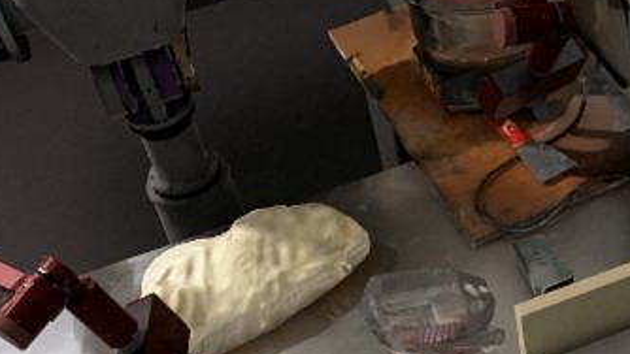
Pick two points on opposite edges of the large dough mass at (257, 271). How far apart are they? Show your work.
True span ≈ 16.7 cm
Endpoints: (233, 224), (284, 321)
Span in the image = √((284 - 233)² + (321 - 224)²) = 110 px
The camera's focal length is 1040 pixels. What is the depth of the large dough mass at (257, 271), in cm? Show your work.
Depth = focal length × true span / span in the image = 1040 × 16.7 / 110 = 157.9 cm
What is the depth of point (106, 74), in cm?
175.5
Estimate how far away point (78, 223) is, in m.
3.111
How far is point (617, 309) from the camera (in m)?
1.125
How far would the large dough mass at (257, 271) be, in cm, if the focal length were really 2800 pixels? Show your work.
Depth = focal length × true span / span in the image = 2800 × 16.7 / 110 = 425.1 cm
